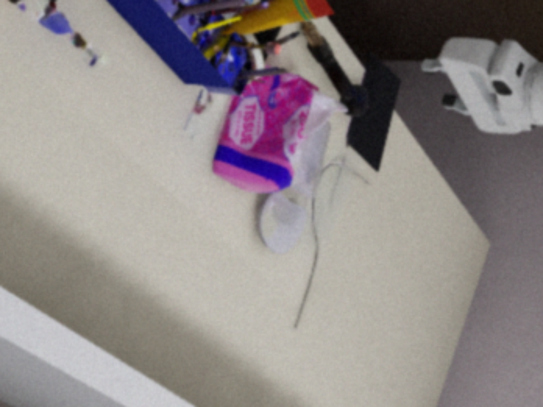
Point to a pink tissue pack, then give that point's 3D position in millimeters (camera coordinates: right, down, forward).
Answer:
(269, 106), at (-4, -156, 1538)

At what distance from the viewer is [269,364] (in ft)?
5.688

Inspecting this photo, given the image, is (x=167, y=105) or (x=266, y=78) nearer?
(x=167, y=105)

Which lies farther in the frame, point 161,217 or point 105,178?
point 161,217

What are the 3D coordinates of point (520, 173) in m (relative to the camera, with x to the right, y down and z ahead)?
(0.649, -0.078, 2.516)

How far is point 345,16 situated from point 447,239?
86.7cm

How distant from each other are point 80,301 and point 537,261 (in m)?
1.384

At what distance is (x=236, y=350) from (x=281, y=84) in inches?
18.23

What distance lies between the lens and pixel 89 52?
4.202 ft

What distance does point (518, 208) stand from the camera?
8.104ft

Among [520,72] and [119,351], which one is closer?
[520,72]

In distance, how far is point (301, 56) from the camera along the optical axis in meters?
1.682

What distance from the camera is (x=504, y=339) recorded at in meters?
2.320

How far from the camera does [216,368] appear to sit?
161.0 cm

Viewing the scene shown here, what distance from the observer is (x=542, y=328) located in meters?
2.286

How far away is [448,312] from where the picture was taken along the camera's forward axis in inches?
91.09

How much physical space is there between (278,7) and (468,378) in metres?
1.327

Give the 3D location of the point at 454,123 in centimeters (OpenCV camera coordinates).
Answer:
(51.6, -22.5, 270.3)
